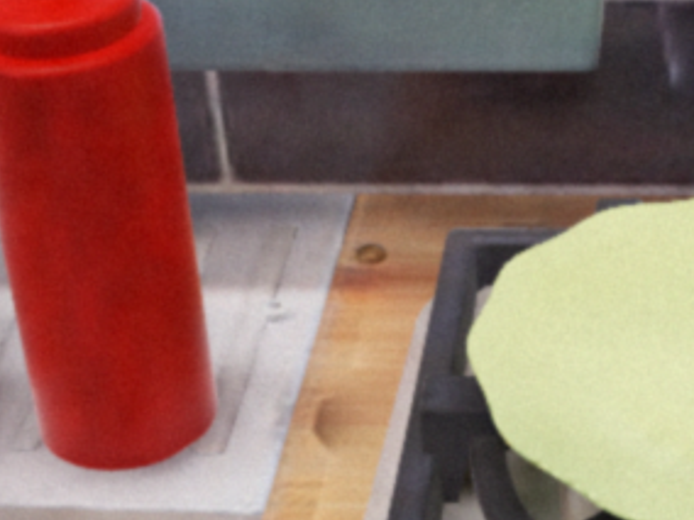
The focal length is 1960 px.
I want to know how far the red ketchup bottle at column 111, row 230 is from the camera. Give it in millimeters. Leave out the unit.

344

What's the range from the camera to pixel column 585, row 8? Give it in millimeters. Leave out the unit.

386

Camera-to-pixel column 79, row 189 range? Give it in millimeters. Leave out the unit.

339

How far is pixel column 465, row 379 from me, looking through this camera? Give it in millimeters. Leave out the unit.

336

From this vantage point, how far off is pixel column 624, row 369? Give it in millimeters. Leave out the unit.

328

